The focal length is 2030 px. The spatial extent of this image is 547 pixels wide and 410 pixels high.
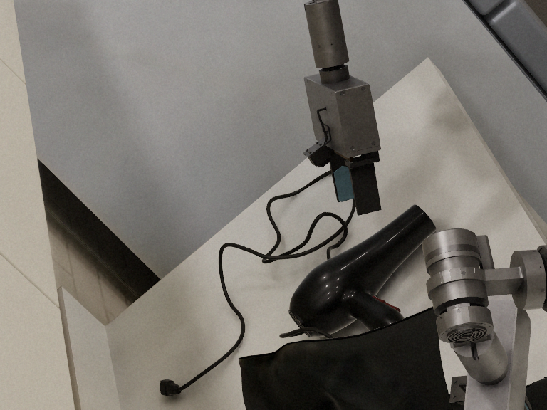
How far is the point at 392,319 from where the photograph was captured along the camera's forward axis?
2.48 metres

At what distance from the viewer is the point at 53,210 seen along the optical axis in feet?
10.86

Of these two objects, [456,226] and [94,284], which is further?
[94,284]

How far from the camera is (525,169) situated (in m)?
3.31

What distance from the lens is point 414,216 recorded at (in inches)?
102.20

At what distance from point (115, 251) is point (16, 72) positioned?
1555 mm

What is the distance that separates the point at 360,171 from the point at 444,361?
0.26 m

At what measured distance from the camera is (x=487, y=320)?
1840mm

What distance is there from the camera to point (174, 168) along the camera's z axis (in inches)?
126.12

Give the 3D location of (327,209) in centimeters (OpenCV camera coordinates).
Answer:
(7.7, 0.7, 285.4)

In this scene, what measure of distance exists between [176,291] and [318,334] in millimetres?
463

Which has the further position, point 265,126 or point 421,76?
point 265,126

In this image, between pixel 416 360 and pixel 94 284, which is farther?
pixel 94 284

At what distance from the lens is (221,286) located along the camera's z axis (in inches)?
114.49

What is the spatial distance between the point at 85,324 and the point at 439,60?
706 millimetres

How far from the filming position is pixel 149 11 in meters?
3.08

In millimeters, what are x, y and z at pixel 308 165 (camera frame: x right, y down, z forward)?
(51, -58, 2987)
